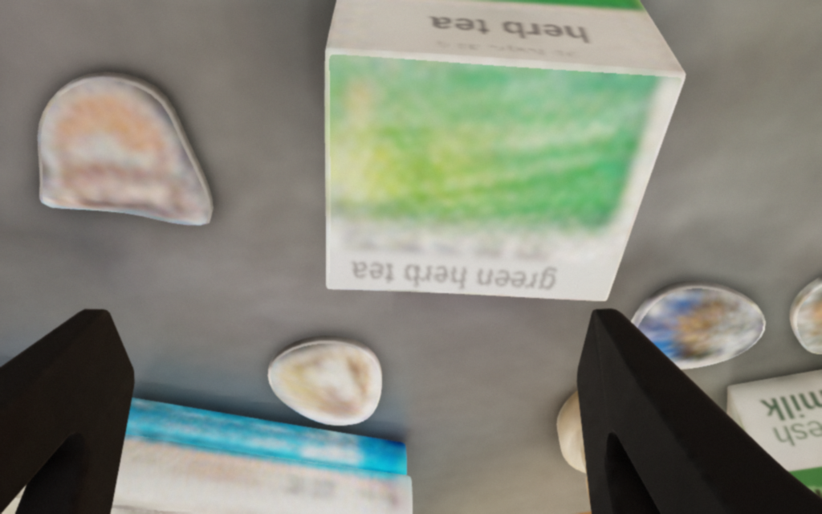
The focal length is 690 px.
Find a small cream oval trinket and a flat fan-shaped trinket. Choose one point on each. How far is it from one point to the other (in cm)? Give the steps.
Small cream oval trinket: at (334, 375), depth ≈ 34.0 cm
Flat fan-shaped trinket: at (112, 145), depth ≈ 25.3 cm
Gap in the image plane ≈ 12.2 cm
Depth gap = 34.0 − 25.3 = 8.7 cm
Distance = √(gap in the image plane² + depth gap²) = √(12.2² + 8.7²) = 15.0 cm
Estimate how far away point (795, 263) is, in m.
0.299
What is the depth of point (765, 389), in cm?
34.5
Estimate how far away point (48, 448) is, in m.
0.073
